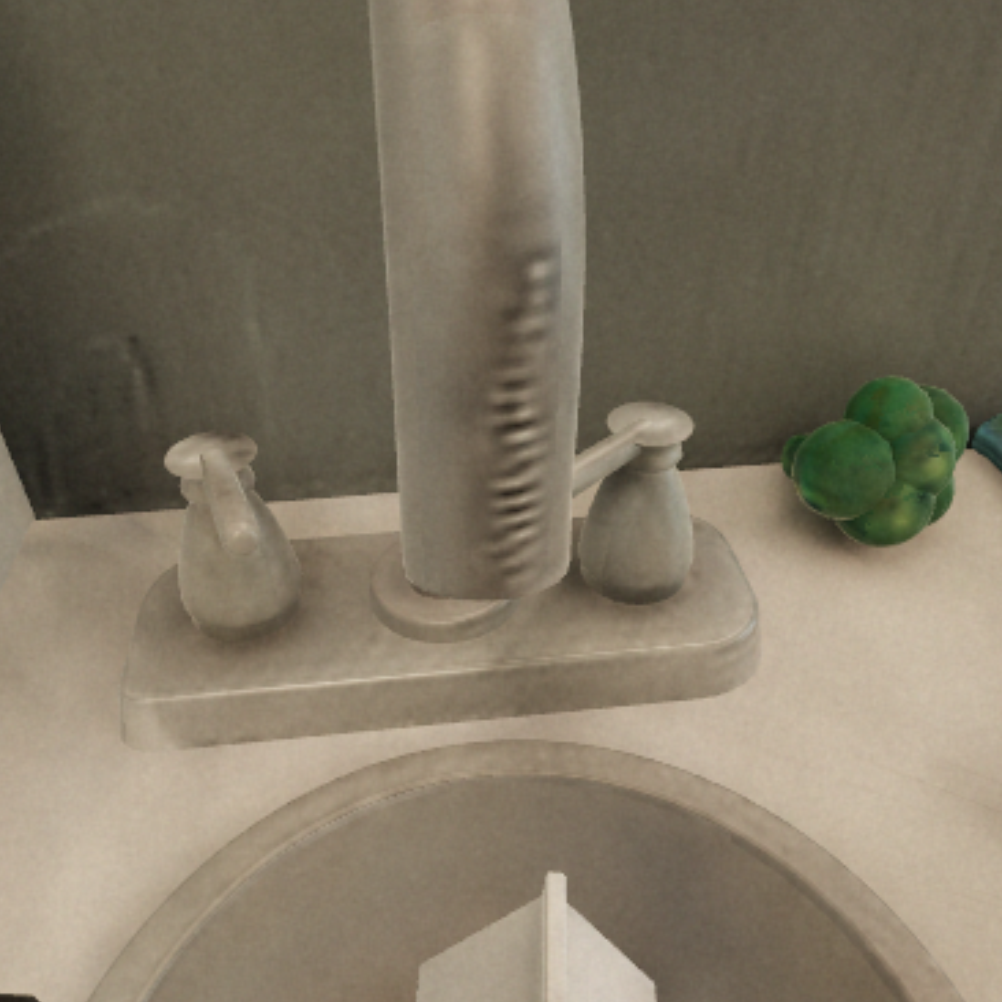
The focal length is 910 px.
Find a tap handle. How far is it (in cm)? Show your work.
Pixel: (639, 535)
Edge pixels: (632, 402), (632, 604)
Size in pixels = 604 − 402 = 202 px
True size ≈ 4.8 cm
Distance from the camera = focal length × true size ÷ size in pixels = 910 × 4.8 ÷ 202 = 21.6 cm
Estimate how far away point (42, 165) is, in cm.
21.6
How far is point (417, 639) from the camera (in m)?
0.21
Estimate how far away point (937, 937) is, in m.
0.17
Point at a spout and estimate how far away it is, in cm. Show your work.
Pixel: (458, 179)
Edge pixels: (380, 204), (583, 192)
Size in pixels = √((583 − 380)² + (204 − 192)²) = 203 px
True size ≈ 1.9 cm
Distance from the camera = focal length × true size ÷ size in pixels = 910 × 1.9 ÷ 203 = 8.5 cm
